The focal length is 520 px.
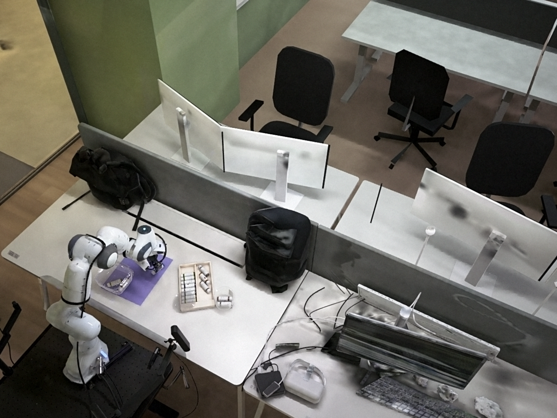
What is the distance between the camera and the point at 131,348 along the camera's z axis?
2.56m

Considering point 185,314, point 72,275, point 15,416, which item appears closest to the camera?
point 72,275

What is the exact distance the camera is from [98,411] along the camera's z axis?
2005 mm

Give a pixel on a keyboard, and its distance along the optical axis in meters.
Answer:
[378, 392], 2.489 meters

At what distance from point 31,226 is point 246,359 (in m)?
1.54

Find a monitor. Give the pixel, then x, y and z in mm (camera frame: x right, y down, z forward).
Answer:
(452, 366), at (770, 697, 2292)

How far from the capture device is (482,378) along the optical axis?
2570mm

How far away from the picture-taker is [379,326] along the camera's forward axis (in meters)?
2.25

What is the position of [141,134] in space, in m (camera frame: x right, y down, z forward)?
(-0.958, -0.522, 3.622)

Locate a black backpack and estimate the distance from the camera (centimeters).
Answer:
(270,242), 262.3 centimeters

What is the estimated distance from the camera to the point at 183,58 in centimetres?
385.2

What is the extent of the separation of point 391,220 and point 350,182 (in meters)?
0.38

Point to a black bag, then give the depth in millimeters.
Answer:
(115,176), 2987 millimeters

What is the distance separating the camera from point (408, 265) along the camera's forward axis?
8.215 ft

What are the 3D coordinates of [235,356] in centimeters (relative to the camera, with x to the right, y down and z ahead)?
(-21.6, 74.2, 260.6)

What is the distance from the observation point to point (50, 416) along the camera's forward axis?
236.3cm

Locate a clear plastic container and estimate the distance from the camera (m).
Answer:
[109, 282], 2.780 m

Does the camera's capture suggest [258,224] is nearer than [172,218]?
Yes

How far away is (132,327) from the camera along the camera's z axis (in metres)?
2.70

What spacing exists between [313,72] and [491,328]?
82.61 inches

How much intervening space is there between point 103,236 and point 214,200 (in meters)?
0.81

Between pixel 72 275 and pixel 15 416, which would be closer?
pixel 72 275
